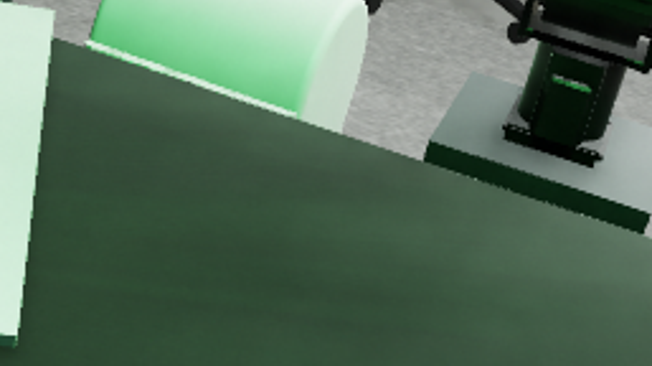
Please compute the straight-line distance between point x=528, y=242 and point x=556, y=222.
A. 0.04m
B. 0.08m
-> A. 0.04m
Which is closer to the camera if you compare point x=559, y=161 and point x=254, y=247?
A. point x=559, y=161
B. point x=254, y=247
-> B. point x=254, y=247
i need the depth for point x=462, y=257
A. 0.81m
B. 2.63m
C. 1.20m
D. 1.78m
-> A. 0.81m
